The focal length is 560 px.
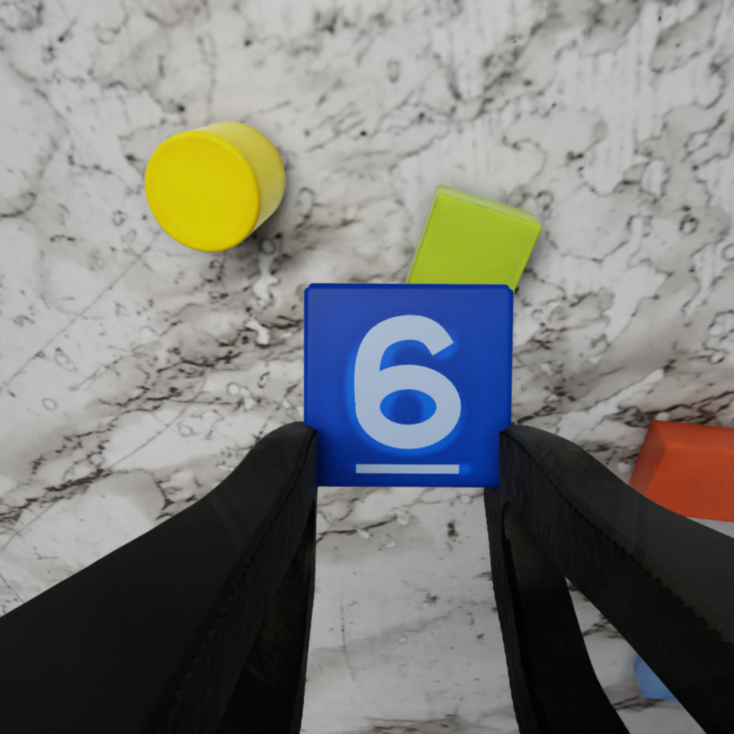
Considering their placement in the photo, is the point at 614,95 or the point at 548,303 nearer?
the point at 614,95

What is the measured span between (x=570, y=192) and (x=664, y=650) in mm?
146

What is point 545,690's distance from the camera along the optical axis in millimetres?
67

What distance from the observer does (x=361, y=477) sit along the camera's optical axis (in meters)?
0.081

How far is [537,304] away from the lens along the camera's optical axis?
0.180m

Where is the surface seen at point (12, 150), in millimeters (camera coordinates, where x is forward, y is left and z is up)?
(173, 109, 67)

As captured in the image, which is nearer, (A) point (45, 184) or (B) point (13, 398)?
(A) point (45, 184)

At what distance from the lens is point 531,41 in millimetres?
147

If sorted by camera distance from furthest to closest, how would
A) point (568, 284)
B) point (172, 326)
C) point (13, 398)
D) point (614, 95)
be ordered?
point (13, 398), point (172, 326), point (568, 284), point (614, 95)

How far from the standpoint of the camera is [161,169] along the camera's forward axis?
0.140 metres

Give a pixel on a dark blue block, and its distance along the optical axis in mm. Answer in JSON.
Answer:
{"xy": [371, 409], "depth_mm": 80}

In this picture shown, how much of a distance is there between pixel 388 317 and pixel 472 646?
0.230 meters

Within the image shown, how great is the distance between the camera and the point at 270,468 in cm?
6.3

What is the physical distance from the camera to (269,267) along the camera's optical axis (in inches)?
7.18

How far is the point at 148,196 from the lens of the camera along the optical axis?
0.144m

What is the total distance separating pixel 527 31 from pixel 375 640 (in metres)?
0.248

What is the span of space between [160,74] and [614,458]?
0.633 feet

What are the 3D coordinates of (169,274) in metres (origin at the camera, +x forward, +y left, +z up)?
(0.187, 0.066, 0.031)

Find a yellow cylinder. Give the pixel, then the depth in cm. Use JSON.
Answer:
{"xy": [201, 196], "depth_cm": 14.2}
